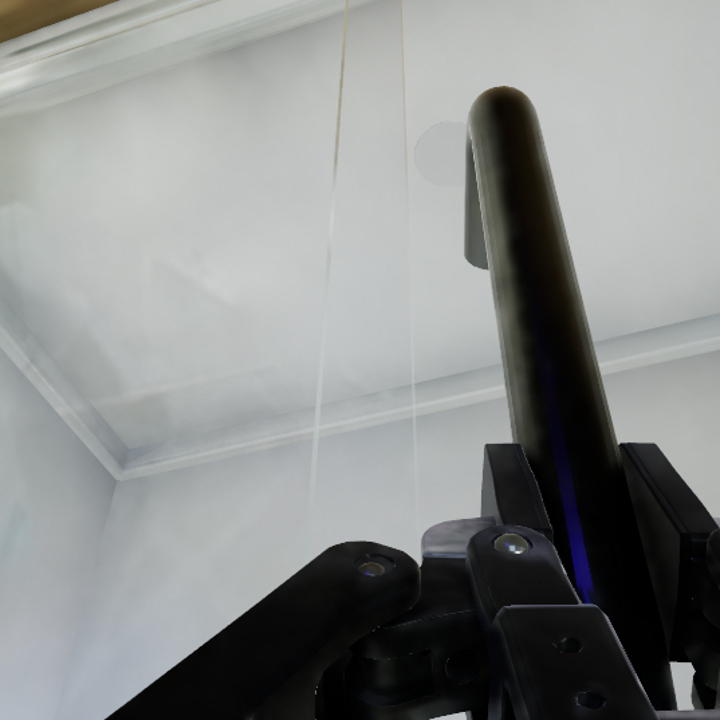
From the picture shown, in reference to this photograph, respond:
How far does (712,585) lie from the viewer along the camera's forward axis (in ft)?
0.40

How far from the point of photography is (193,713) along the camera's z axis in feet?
0.29

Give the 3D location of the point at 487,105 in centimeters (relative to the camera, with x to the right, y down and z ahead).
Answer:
(3.4, -6.9, 24.2)

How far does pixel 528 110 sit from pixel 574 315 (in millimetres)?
82

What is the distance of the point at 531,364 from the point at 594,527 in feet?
0.13

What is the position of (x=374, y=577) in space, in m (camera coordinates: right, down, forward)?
(0.002, 0.027, 0.114)

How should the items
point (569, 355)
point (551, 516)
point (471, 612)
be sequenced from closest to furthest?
1. point (471, 612)
2. point (551, 516)
3. point (569, 355)

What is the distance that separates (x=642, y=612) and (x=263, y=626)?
0.203ft

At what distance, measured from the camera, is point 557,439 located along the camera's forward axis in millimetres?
157

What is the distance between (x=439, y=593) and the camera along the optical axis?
0.12 m

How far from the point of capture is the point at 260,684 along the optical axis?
0.09 metres

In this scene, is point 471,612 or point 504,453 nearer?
point 471,612

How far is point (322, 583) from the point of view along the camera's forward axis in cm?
11.2

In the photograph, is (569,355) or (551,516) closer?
(551,516)

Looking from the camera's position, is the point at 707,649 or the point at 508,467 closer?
the point at 707,649

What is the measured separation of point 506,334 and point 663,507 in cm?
5.6

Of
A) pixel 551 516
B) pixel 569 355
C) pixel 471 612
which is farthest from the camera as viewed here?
pixel 569 355

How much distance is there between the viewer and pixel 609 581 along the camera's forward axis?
137 mm

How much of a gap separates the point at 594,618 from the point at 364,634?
28 millimetres

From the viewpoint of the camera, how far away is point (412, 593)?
11.4 centimetres

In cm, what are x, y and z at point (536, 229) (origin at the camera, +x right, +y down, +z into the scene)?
(3.9, -2.9, 19.9)

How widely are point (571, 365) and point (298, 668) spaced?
9.2cm

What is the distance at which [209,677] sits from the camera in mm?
95
